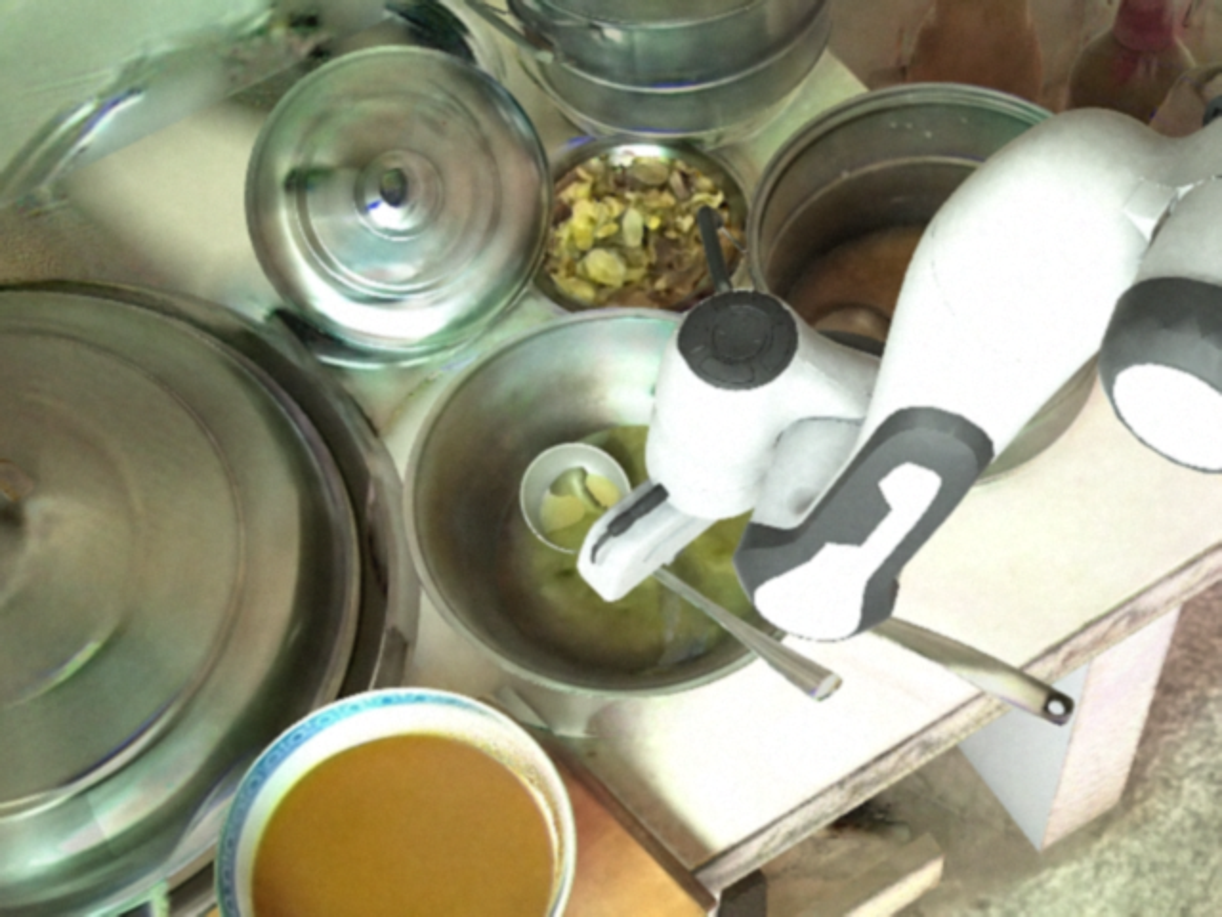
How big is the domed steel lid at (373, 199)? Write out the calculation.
Actual size ≈ 25.2 cm
Edge pixels: (244, 199), (553, 199)
Apparent size = 553 - 244 = 309 px
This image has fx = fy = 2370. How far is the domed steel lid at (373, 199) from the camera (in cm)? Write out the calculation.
Distance from the camera = focal length × actual size / apparent size = 2370 × 25.2 / 309 = 193.3 cm
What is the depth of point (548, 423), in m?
1.884
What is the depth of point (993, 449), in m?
1.252
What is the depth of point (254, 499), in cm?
181.7
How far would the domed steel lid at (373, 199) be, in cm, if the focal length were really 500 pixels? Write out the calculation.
Distance from the camera = focal length × actual size / apparent size = 500 × 25.2 / 309 = 40.8 cm
